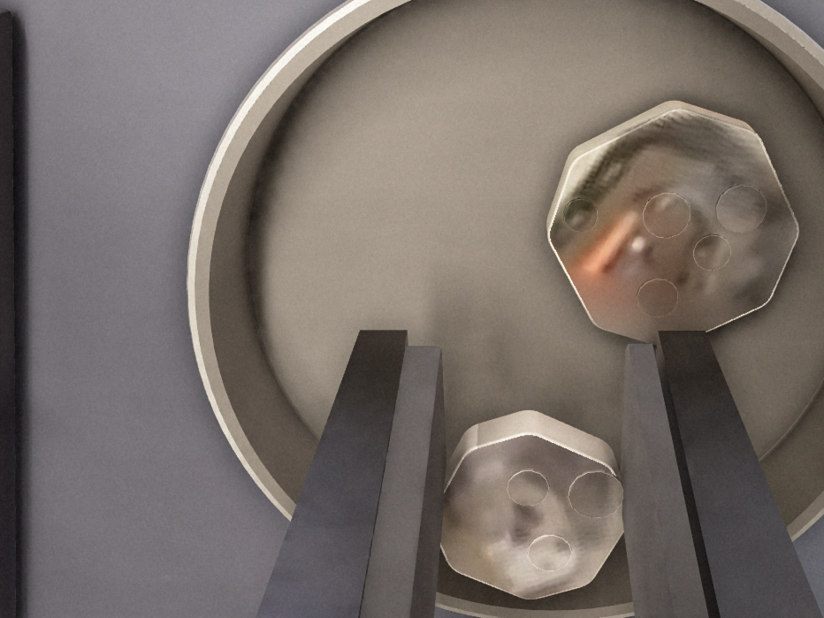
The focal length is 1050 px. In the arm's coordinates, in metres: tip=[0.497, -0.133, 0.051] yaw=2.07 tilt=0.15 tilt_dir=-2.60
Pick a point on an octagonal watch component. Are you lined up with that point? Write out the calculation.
Octagonal watch component: pixel (712, 197)
Going straight down, the gripper lands at: (530, 322)
Offset right in the image ≈ 0.018 m
Offset up in the image ≈ 0.015 m
Image right, in the arm's axes = (cos(yaw), sin(yaw)) = (cos(2.07), sin(2.07)) = (-0.479, 0.878)
Image up, in the arm's axes = (-sin(yaw), cos(yaw)) = (-0.878, -0.479)
Move = offset right * image right + offset up * image up = 0.018 * (-0.479, 0.878) + 0.015 * (-0.878, -0.479) = (-0.022, 0.009) m
New position = tip + move = (0.497, -0.133) + (-0.022, 0.009) = (0.475, -0.124) m
Length of the move = sqrt((-0.022)^2 + 0.009^2) = 0.024 m
Lined up (within 0.02 m)? 0.024 >= 0.02, so no
